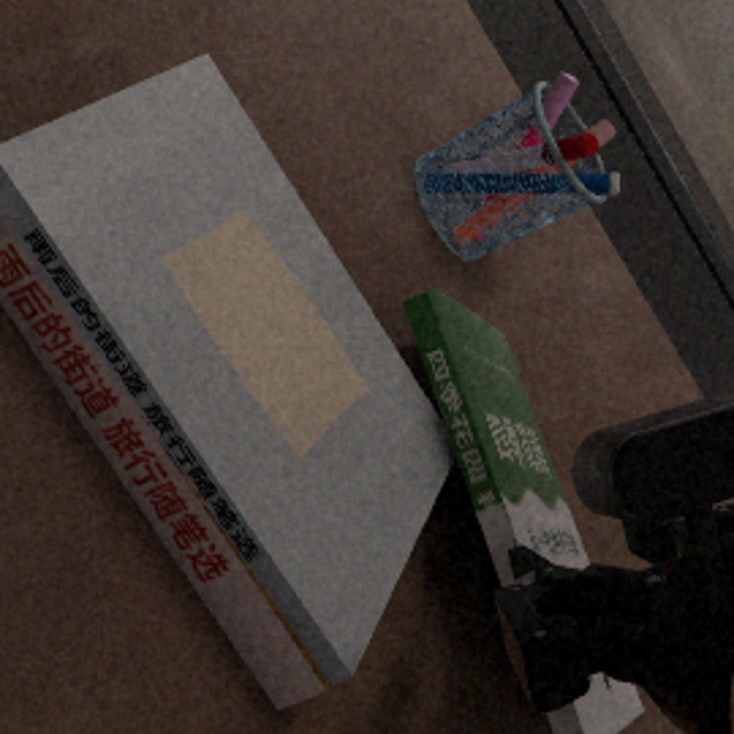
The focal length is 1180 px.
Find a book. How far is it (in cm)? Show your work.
Location: (313, 477)
Endpoints: (85, 106), (404, 567)
Apparent size = sqrt((404 - 85)**2 + (567 - 106)**2) = 561 px
Physical size ~ 23.4 cm
Distance from the camera = focal length * physical size / apparent size = 1180 * 23.4 / 561 = 49.2 cm
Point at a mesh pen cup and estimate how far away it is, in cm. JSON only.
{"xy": [447, 218], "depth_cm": 78.1}
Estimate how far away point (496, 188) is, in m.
0.791
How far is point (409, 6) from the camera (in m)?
0.946
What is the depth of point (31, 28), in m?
0.516
